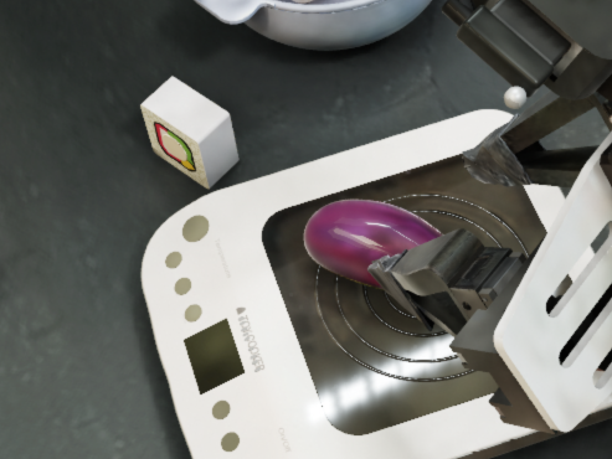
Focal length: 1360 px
Q: what is distance of the surface at <328, 161> to the camera
A: approx. 60.2 cm
Q: what is distance of the surface at <438, 314> to the camera
A: approx. 47.0 cm
Q: what is distance of the surface at <171, 32> to the camera
A: approx. 69.8 cm
Q: what is distance of the surface at <400, 159> to the camera
A: approx. 59.9 cm
Q: what is distance of the surface at <386, 385> to the camera
A: approx. 53.8 cm
